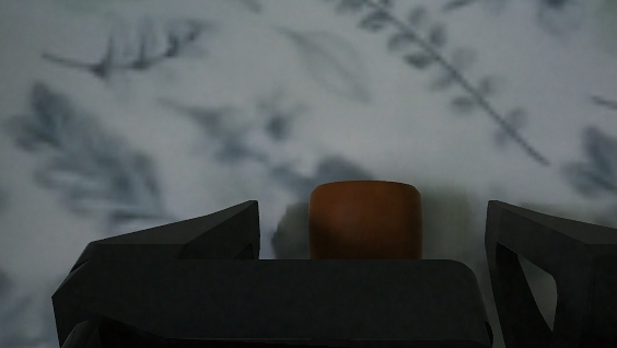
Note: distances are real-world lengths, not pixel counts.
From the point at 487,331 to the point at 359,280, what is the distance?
22 mm

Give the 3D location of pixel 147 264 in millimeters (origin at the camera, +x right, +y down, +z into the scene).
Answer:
(-27, 15, 123)

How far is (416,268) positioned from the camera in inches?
4.71

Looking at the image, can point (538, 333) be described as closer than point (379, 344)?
No

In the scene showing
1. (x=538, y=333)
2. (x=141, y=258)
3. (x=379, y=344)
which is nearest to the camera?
(x=379, y=344)

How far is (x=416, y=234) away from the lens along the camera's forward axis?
187mm

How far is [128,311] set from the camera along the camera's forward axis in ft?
0.381

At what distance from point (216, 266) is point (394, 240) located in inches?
2.76

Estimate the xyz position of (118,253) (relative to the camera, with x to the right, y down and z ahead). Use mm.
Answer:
(-33, 14, 126)

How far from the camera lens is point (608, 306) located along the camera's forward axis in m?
0.125

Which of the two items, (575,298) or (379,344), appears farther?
(575,298)

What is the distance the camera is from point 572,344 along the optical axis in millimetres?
132

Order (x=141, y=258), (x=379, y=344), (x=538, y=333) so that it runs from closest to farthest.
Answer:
(x=379, y=344), (x=141, y=258), (x=538, y=333)

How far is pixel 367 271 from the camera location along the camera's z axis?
0.393 ft

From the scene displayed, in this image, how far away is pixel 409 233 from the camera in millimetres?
184

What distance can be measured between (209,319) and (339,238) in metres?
0.072

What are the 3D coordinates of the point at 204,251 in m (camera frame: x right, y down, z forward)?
(-0.020, 0.015, 0.140)

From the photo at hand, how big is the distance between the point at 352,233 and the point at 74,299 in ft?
0.264

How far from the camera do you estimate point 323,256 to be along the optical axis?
0.185 m

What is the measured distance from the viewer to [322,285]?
4.66 inches

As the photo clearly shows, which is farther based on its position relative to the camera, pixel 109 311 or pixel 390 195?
pixel 390 195

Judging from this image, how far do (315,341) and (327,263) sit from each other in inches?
0.82
